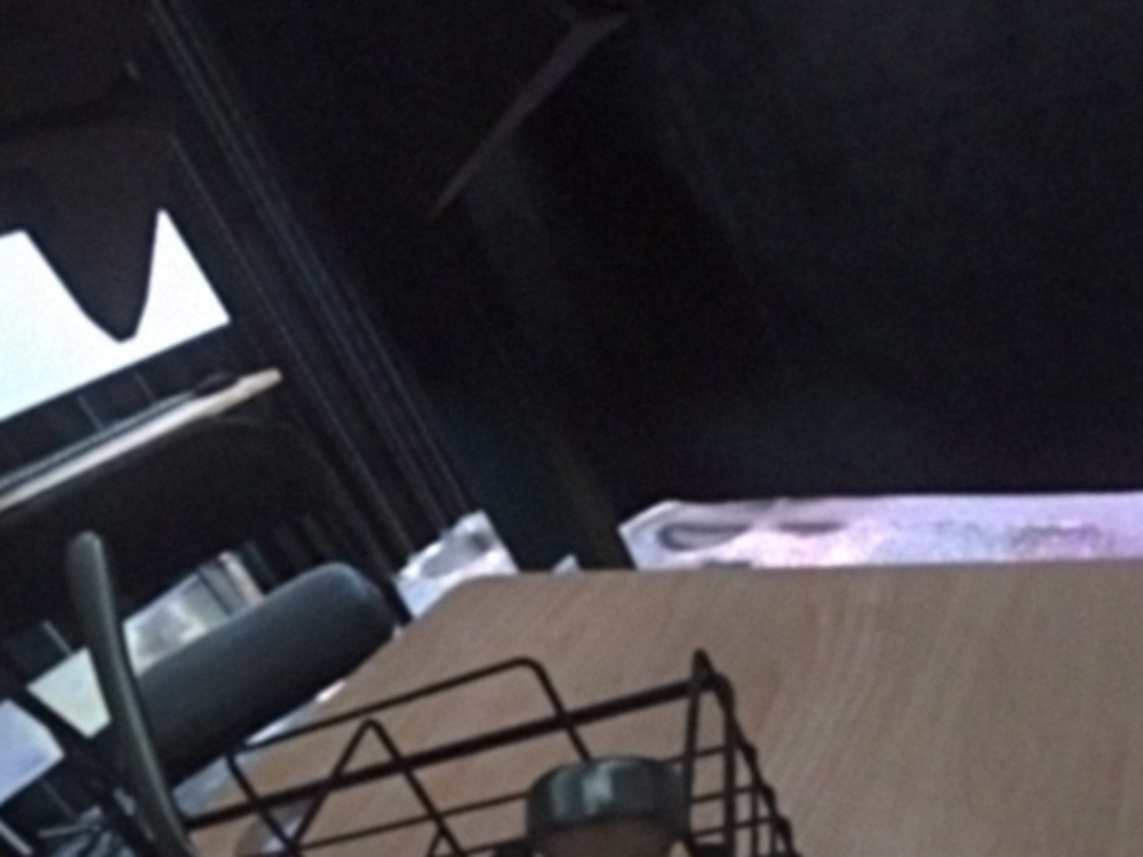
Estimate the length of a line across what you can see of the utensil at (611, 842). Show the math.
Real span ≈ 1.6 cm
Opposite edges: (532, 849), (679, 837)
Apparent span = sqrt((679 - 532)^2 + (849 - 837)^2) = 147 px
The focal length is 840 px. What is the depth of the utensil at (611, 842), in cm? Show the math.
Distance from the camera = focal length * real span / apparent span = 840 * 1.6 / 147 = 9.1 cm
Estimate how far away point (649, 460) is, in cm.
175.1
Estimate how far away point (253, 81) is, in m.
1.261
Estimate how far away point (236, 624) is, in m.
1.296
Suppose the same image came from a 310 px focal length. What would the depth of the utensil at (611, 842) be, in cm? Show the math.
Distance from the camera = focal length * real span / apparent span = 310 * 1.6 / 147 = 3.4 cm
